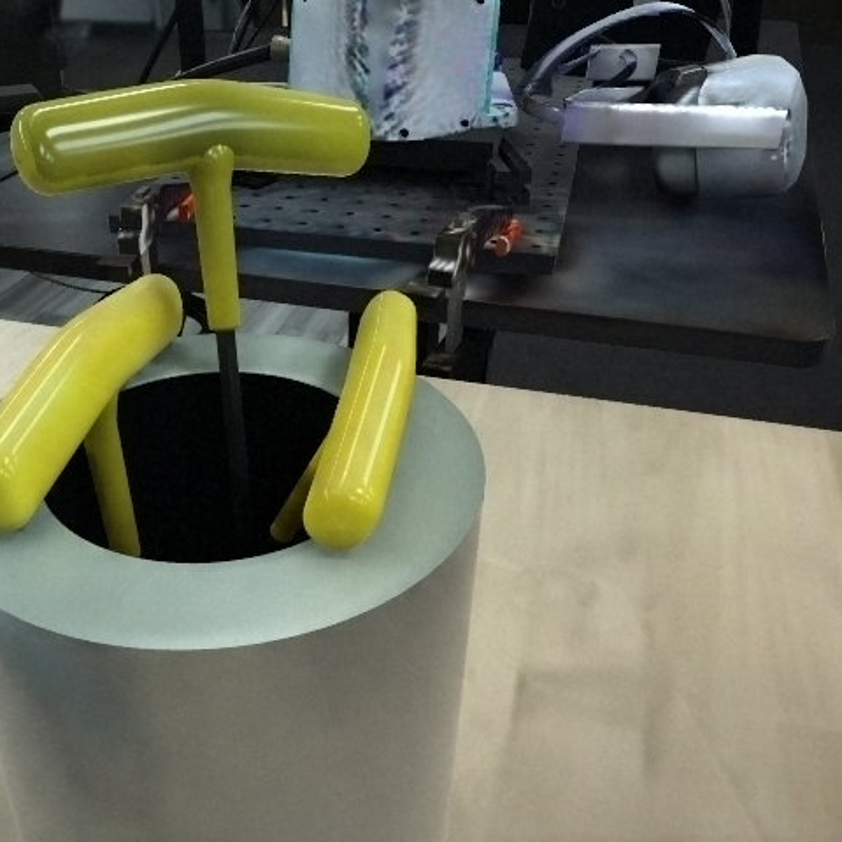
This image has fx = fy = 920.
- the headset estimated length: 0.186 meters
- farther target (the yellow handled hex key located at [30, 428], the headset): the headset
